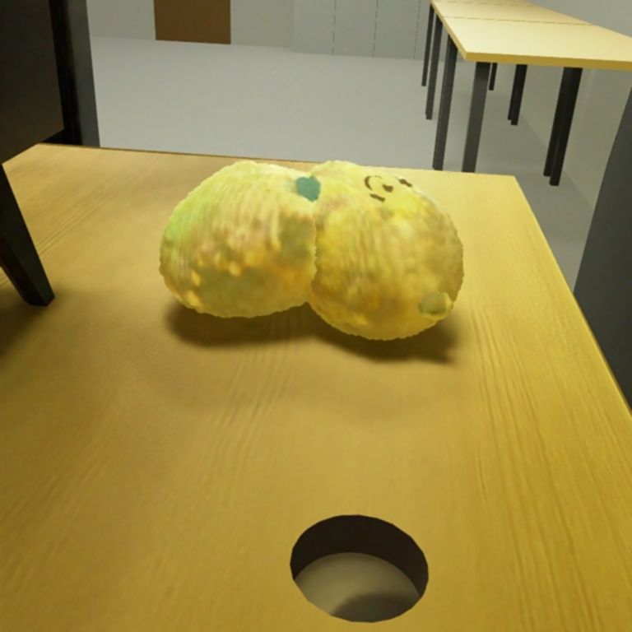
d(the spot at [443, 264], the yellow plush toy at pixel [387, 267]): 42 mm
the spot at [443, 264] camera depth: 449 mm
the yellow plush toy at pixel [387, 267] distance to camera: 431 mm
